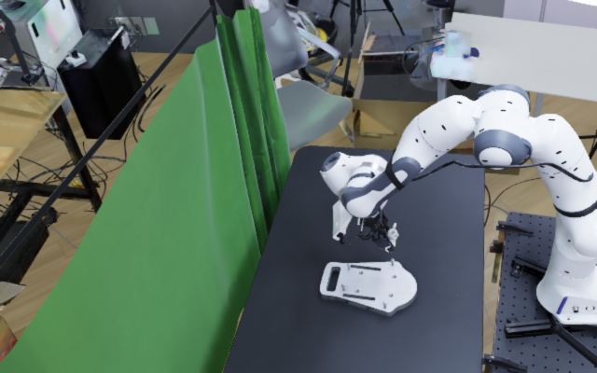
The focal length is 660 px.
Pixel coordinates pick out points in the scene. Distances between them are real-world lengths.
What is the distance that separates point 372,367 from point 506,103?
78.3 cm

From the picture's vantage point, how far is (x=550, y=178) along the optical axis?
1.471 metres

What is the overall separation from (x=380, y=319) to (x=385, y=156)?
0.717 metres

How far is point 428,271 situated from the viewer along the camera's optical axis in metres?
1.986

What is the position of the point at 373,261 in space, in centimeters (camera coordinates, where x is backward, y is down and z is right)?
(-203.7, 23.1, 23.1)

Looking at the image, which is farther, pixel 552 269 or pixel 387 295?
pixel 387 295

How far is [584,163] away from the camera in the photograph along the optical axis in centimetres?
144.9

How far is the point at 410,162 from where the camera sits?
1536 mm

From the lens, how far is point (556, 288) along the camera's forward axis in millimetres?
1726

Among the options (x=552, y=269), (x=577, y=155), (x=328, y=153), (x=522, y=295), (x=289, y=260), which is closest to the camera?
(x=577, y=155)

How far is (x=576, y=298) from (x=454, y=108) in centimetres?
64.9

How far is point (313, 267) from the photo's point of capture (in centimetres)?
204.4

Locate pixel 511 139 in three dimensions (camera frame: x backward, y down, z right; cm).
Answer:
(-138.4, -9.9, 44.6)

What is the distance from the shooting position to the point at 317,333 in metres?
1.864

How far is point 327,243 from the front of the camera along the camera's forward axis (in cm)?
211.0

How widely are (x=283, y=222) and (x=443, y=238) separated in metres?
0.523

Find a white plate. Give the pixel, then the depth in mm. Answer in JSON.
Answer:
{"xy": [384, 296], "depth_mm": 1910}

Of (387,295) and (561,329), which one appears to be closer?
(561,329)
